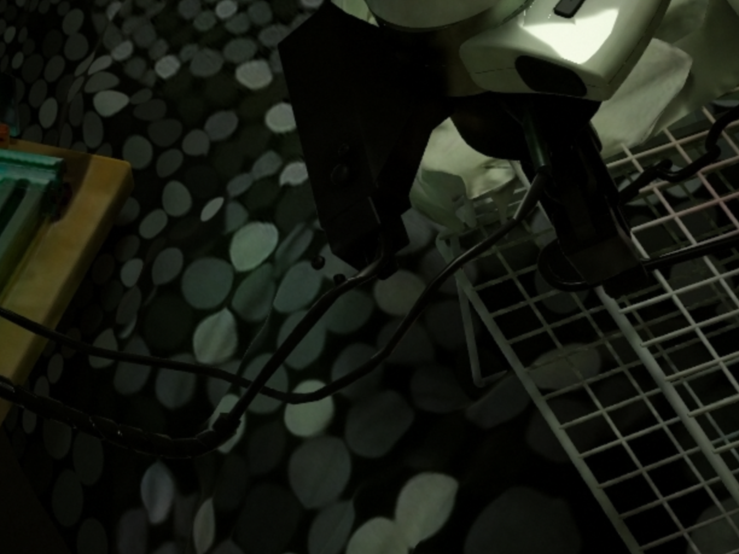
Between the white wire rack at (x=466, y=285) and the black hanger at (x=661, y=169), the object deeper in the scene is the white wire rack.
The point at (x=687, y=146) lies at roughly 5.7 ft from the camera.
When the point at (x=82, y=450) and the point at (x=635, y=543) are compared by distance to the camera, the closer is the point at (x=635, y=543).
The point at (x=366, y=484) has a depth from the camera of 5.8 ft.
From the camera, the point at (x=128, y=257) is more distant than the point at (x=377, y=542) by 0.9 ft.
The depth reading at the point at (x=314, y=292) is 6.2 ft.
